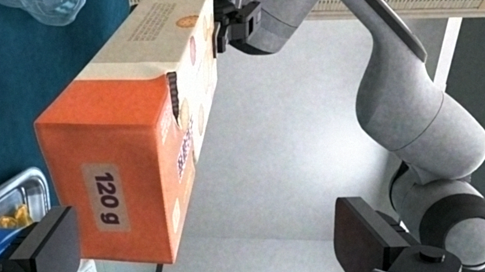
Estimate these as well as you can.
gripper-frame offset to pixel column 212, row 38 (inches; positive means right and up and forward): 0.4, 2.3, 9.1
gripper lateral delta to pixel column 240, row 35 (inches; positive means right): 1.5
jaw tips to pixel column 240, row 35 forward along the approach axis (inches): 10.7
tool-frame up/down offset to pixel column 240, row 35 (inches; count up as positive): 2.4
